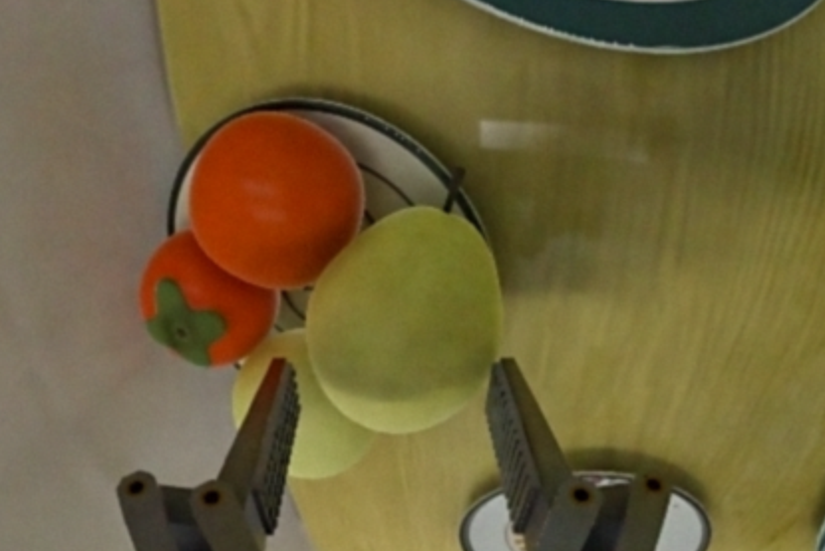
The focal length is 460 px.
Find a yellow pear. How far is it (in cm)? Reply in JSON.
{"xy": [410, 295], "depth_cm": 14.1}
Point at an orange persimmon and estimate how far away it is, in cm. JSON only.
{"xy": [261, 229], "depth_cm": 15.4}
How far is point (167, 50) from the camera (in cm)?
19.3
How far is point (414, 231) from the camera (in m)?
0.150
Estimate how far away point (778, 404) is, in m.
0.179
